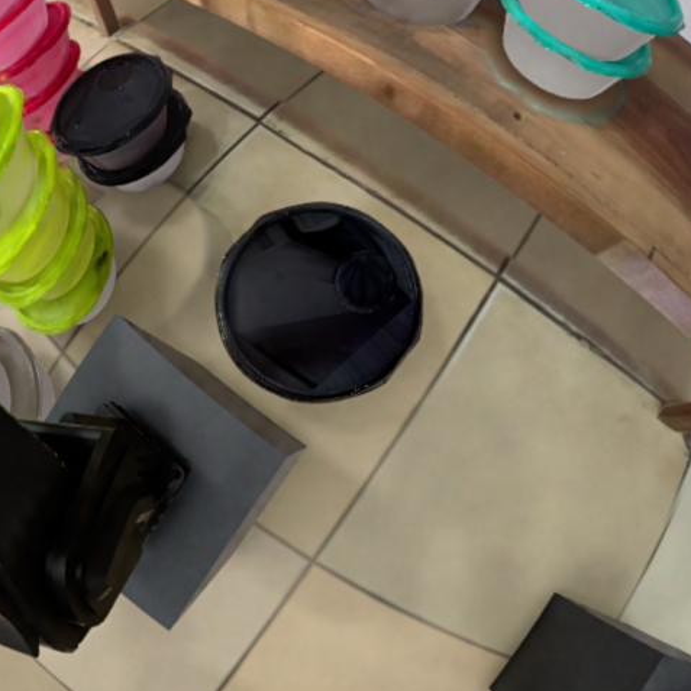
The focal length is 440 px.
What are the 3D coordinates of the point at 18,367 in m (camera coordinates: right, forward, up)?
(-0.348, 0.380, -0.029)

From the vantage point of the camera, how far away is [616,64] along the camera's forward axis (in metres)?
0.247

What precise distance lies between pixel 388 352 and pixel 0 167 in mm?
348

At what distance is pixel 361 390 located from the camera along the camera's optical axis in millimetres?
364

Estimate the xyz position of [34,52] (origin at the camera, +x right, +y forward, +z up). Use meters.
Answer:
(-0.366, 0.330, 0.302)

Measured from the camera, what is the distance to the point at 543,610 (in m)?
0.398

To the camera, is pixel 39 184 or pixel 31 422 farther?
pixel 39 184

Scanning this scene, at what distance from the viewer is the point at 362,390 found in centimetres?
36.5

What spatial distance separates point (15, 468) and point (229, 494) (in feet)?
0.489

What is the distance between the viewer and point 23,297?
33.7cm

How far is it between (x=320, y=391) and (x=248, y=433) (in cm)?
12.9

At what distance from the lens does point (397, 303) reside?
1.267 feet

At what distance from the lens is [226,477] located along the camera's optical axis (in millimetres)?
241

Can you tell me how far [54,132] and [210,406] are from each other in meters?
0.366

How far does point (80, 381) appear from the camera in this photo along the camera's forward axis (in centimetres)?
24.8

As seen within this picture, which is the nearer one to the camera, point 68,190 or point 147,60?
point 68,190

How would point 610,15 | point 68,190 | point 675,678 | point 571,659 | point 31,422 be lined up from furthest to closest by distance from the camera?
1. point 68,190
2. point 571,659
3. point 675,678
4. point 610,15
5. point 31,422

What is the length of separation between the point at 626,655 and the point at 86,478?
0.396 meters

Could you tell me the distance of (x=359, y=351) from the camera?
0.377 meters

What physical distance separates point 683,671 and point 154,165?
69.3 cm

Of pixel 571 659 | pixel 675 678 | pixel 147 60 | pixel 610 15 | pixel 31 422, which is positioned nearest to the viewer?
pixel 31 422

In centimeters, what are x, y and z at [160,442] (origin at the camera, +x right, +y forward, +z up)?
(-11.1, 24.3, -5.7)

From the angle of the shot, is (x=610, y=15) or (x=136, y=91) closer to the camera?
(x=610, y=15)
